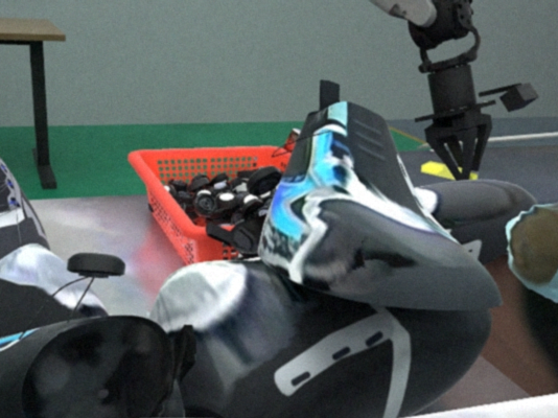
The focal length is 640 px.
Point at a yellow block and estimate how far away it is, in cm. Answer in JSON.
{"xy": [432, 169], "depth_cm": 91.5}
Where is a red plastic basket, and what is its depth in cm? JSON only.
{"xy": [144, 167], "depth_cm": 78.8}
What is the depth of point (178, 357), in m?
0.309
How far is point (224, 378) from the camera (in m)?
0.394
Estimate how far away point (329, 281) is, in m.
0.363
